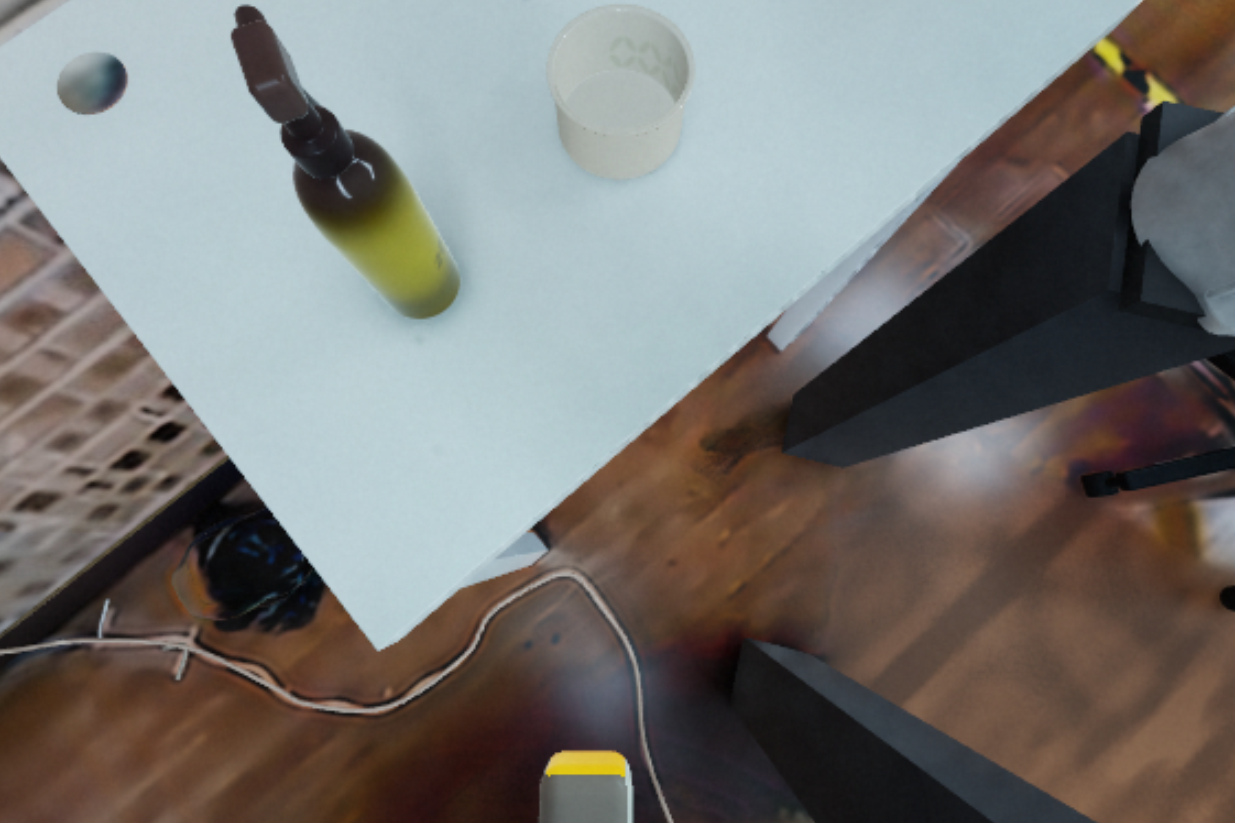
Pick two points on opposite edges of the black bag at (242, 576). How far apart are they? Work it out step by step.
Real size ≈ 19.9 cm
Opposite edges: (217, 524), (258, 607)
Size in the image = sqrt((258 - 217)^2 + (607 - 524)^2) = 93 px
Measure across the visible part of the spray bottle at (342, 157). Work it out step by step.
Real size ≈ 4.9 cm
Opposite edges: (297, 194), (369, 136)
Size in the image = sqrt((369 - 297)^2 + (194 - 136)^2) = 92 px
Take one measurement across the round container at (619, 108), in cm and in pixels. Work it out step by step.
Real size ≈ 9.9 cm
Opposite edges: (550, 92), (690, 92)
Size in the image = 690 - 550 = 140 px
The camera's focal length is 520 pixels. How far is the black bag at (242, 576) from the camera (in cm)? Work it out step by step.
Depth = focal length * real size / size in the image = 520 * 19.9 / 93 = 111.3 cm
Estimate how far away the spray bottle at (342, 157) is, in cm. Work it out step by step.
Depth = focal length * real size / size in the image = 520 * 4.9 / 92 = 27.7 cm
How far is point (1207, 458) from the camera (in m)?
1.016
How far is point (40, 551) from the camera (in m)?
0.930
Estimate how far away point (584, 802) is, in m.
0.097
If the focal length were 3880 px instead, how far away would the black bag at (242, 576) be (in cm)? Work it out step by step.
Depth = focal length * real size / size in the image = 3880 * 19.9 / 93 = 830.2 cm
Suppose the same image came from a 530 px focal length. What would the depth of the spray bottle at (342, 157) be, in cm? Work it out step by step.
Depth = focal length * real size / size in the image = 530 * 4.9 / 92 = 28.2 cm
